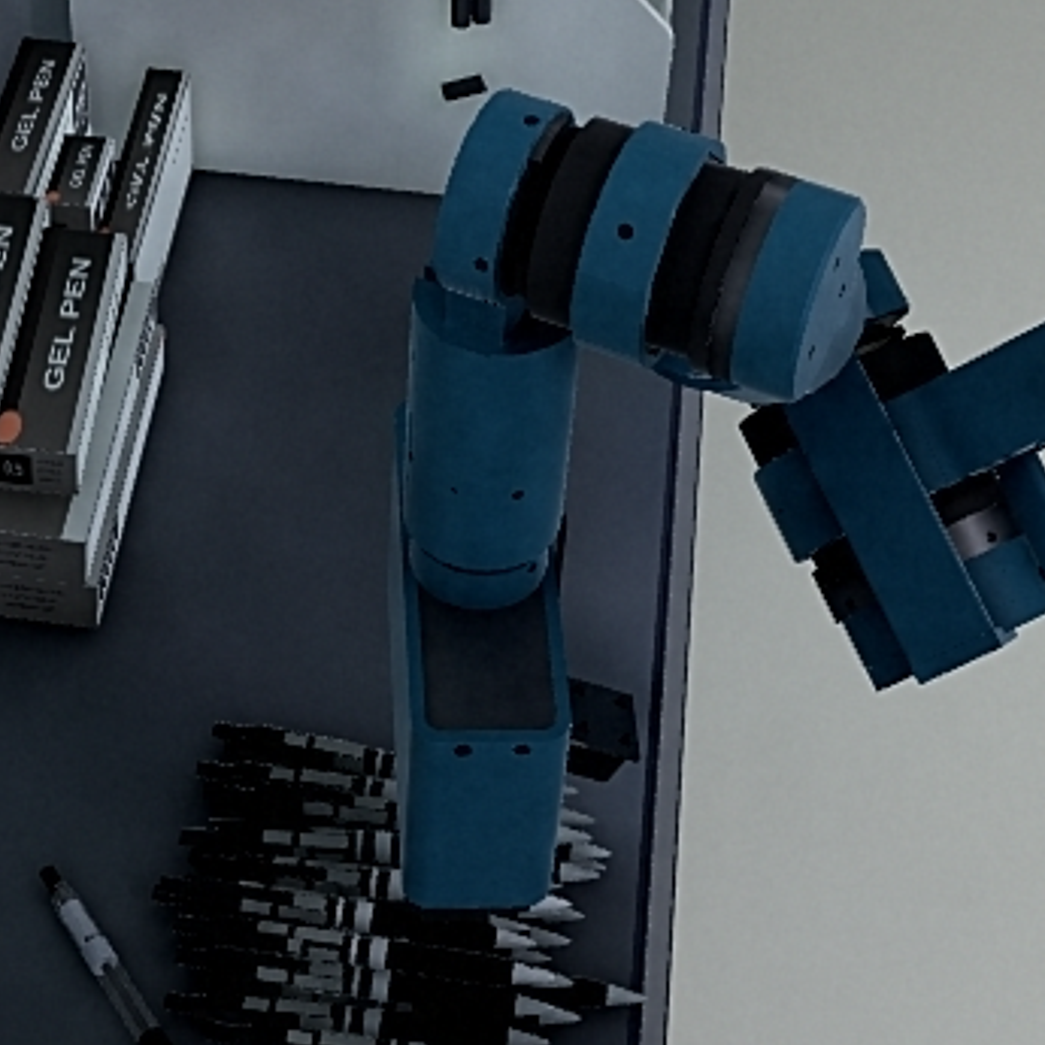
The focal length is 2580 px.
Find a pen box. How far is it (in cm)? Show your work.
Position in the image: (74, 280)
Opposite edges: (12, 350), (105, 370)
Size in pixels = √((105 − 12)² + (370 − 350)²) = 95 px
Real size ≈ 4.1 cm
Distance from the camera = focal length × real size ÷ size in pixels = 2580 × 4.1 ÷ 95 = 111.3 cm
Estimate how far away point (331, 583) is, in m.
1.11
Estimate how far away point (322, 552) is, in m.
1.12
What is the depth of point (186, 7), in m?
1.22
